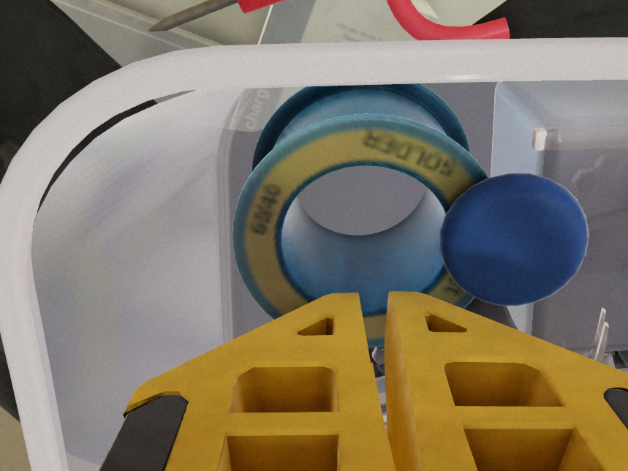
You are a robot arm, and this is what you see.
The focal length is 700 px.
The lateral shift required before the jaws line up with point (458, 214) is 1.2 cm to the right.
The lateral offset of point (61, 99) from the gripper fingertips is 5.1 cm to the left.
Along the tool axis, point (61, 99) sits beyond the tool tip by 3.4 cm.
